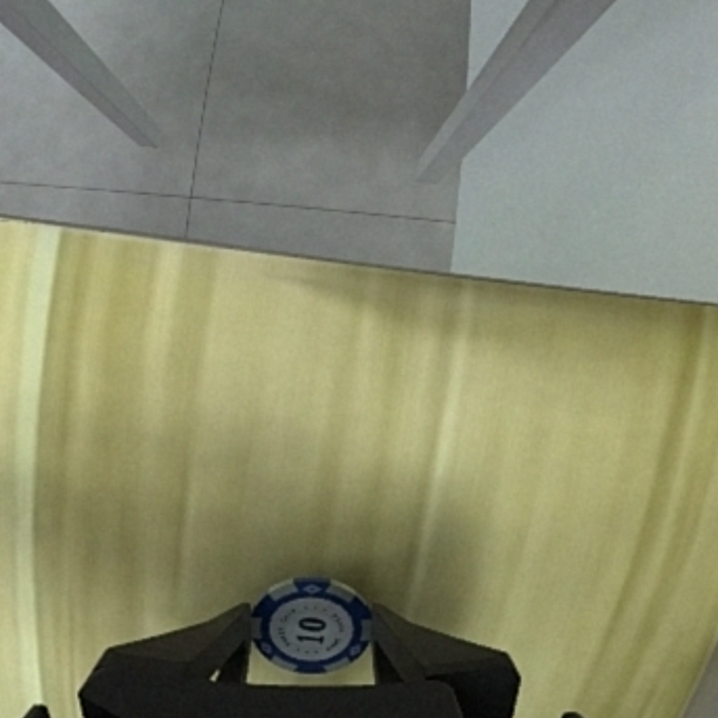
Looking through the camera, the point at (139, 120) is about 73.6 centimetres away.
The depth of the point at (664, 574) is 19.7 centimetres.
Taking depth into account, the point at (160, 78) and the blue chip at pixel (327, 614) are 96.0 centimetres apart.
